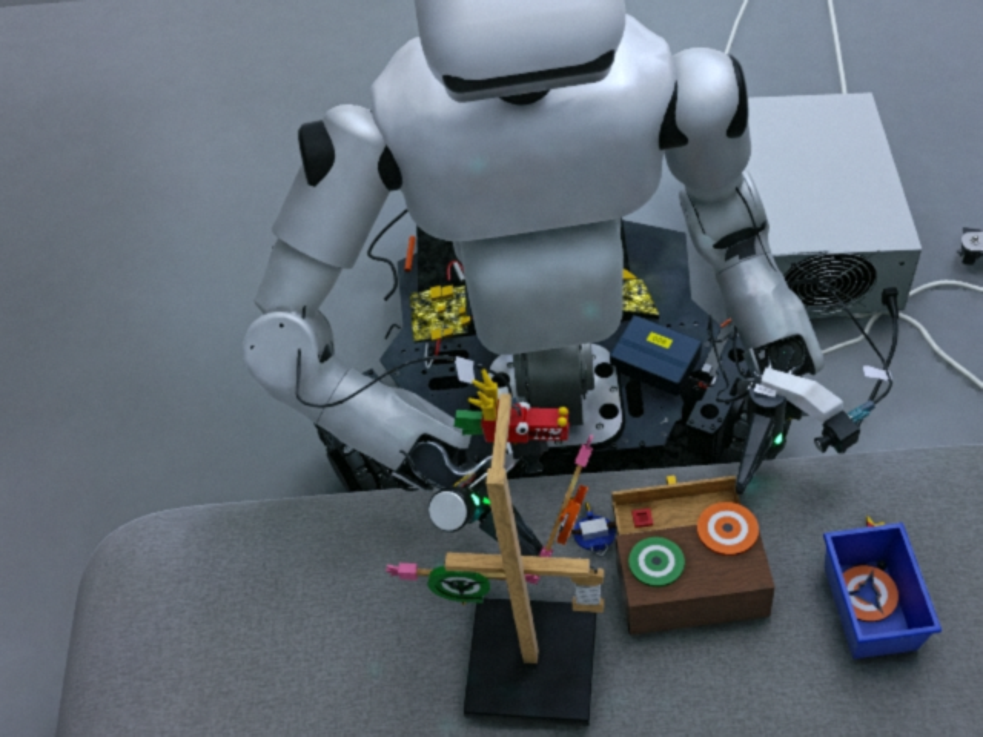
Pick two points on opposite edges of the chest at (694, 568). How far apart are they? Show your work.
Physical size ≈ 15.5 cm
Edges: (683, 482), (702, 624)
Size in the image = √((702 - 683)² + (624 - 482)²) = 143 px
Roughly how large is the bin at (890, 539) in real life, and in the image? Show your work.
Physical size ≈ 12.7 cm
Edges: (860, 528), (899, 652)
Size in the image = √((899 - 860)² + (652 - 528)²) = 130 px
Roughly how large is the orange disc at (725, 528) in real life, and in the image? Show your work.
Physical size ≈ 6.2 cm
Edges: (697, 528), (758, 528)
Size in the image = 758 - 697 = 61 px
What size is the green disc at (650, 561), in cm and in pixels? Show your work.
Physical size ≈ 5.6 cm
Edges: (628, 561), (684, 561)
Size in the image = 684 - 628 = 56 px
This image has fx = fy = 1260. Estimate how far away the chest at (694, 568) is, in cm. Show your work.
Depth = focal length · physical size / size in the image = 1260 · 15.5 / 143 = 136.6 cm
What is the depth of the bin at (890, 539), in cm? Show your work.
Depth = focal length · physical size / size in the image = 1260 · 12.7 / 130 = 123.1 cm
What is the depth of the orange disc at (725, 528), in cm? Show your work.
Depth = focal length · physical size / size in the image = 1260 · 6.2 / 61 = 128.1 cm
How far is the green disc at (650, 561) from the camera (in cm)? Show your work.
Depth = focal length · physical size / size in the image = 1260 · 5.6 / 56 = 126.0 cm
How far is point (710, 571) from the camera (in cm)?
126.9
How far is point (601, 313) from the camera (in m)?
1.382
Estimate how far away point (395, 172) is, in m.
1.193
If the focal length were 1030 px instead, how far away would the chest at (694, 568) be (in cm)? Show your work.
Depth = focal length · physical size / size in the image = 1030 · 15.5 / 143 = 111.6 cm
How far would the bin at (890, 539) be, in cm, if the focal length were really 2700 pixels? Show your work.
Depth = focal length · physical size / size in the image = 2700 · 12.7 / 130 = 263.8 cm
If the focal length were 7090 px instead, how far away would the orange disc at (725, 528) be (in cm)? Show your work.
Depth = focal length · physical size / size in the image = 7090 · 6.2 / 61 = 720.6 cm
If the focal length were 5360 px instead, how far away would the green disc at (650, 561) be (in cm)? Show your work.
Depth = focal length · physical size / size in the image = 5360 · 5.6 / 56 = 536.0 cm
